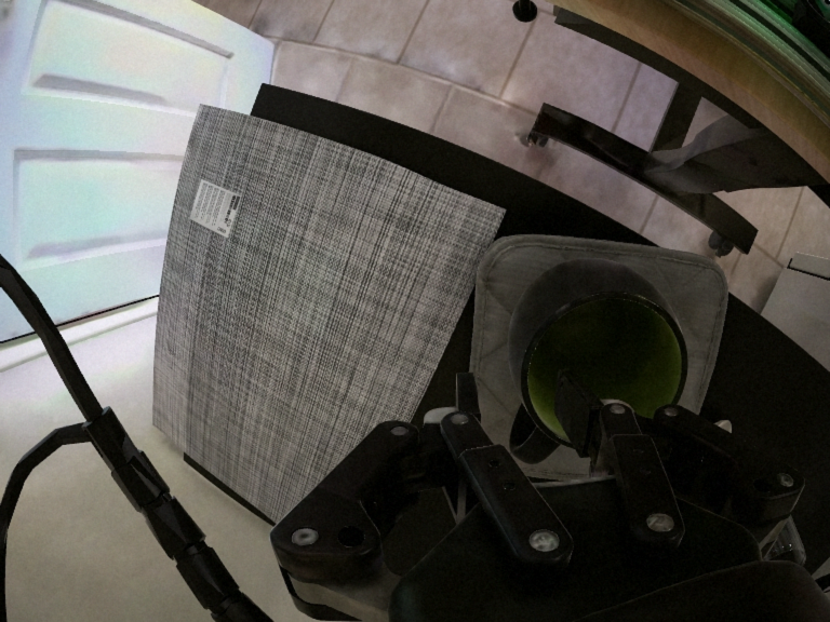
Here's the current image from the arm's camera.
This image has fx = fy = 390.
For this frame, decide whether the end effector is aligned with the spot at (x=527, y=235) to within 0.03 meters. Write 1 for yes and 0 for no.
0
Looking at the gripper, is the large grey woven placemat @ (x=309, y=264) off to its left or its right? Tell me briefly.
The answer is left.
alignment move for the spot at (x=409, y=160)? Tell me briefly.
0.056 meters to the left and 0.116 meters up.
